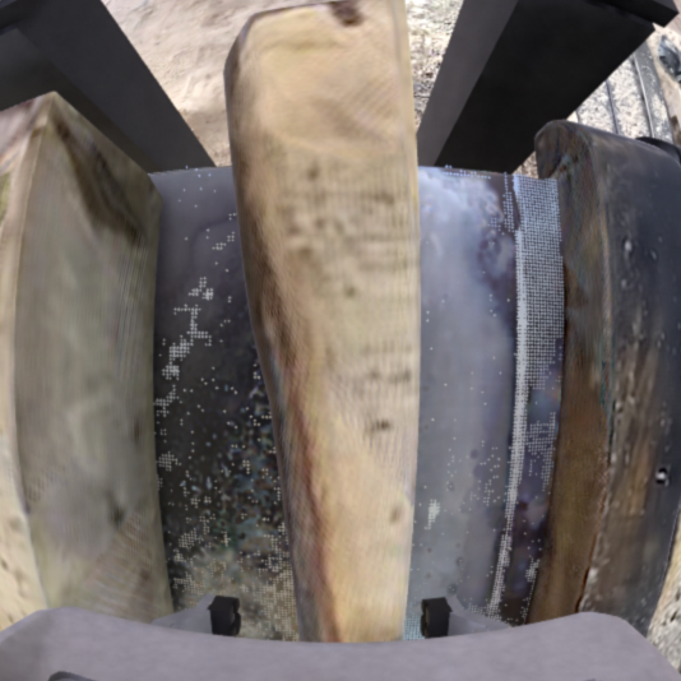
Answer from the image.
Check which of pixel 476,199 and pixel 436,652 is farther from the camera.
Answer:
pixel 476,199
Pixel 170,114 nearer to the lens than pixel 384,186?
Answer:
no
the depth at the pale wooden plank at 364,338? Report lengths in cm. Round it. Spell it out.
Answer:
twelve centimetres
I need to know: is pixel 162,358 nearer the camera than pixel 51,58 is?
Answer:
yes
Say the depth of pixel 385,209. Report lengths in cm. Round it. Spell it out.
Answer:
twelve centimetres
what's the real distance the pale wooden plank at 364,338 to pixel 170,114
Report lengths in cm. Round it. Spell it out.
Answer:
seventy-three centimetres
Distance between pixel 385,209 and pixel 476,199 please
Report lengths in cm. Round it. Spell it out.
Answer:
thirteen centimetres
